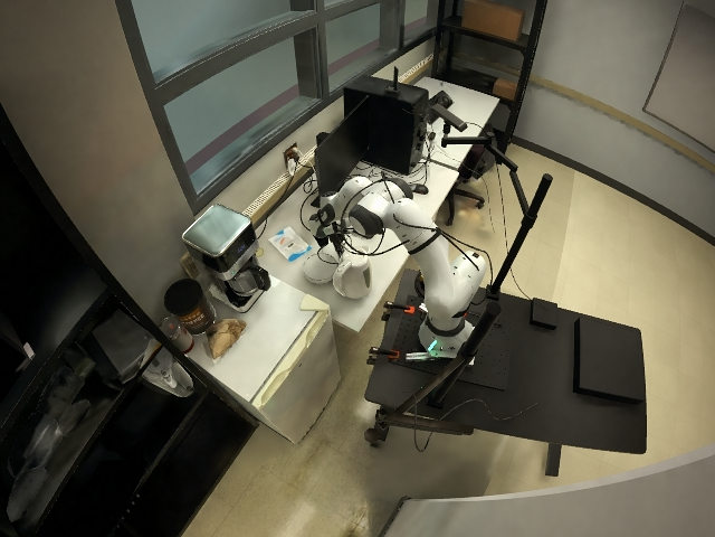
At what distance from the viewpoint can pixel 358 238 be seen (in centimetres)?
179.4

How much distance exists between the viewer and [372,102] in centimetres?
182.0

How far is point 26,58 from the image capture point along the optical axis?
48.7 cm

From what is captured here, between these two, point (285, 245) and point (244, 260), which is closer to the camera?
point (244, 260)

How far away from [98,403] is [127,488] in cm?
47.2

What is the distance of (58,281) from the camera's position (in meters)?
0.741

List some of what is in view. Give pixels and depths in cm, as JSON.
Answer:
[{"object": "white kettle", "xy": [350, 283], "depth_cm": 149.6}, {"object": "black monitor", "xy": [331, 168], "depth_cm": 159.1}, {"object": "crumpled brown paper bag", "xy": [220, 337], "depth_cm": 124.9}, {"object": "white mini fridge", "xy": [287, 394], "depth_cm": 134.4}]

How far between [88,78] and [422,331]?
1.331 metres

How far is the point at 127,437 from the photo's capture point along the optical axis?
1165 millimetres

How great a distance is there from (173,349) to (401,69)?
2632 mm

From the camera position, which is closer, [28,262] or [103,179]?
[28,262]

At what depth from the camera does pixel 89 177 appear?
2.689 ft

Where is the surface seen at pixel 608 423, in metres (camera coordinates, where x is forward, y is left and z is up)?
(1.093, -0.987, -0.609)

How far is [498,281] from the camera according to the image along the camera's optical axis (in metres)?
1.373

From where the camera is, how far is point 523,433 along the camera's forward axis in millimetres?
1109

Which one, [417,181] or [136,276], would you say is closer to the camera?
[136,276]

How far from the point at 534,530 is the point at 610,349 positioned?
1231 millimetres

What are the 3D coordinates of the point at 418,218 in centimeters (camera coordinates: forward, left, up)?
(97.0, -16.6, 13.6)
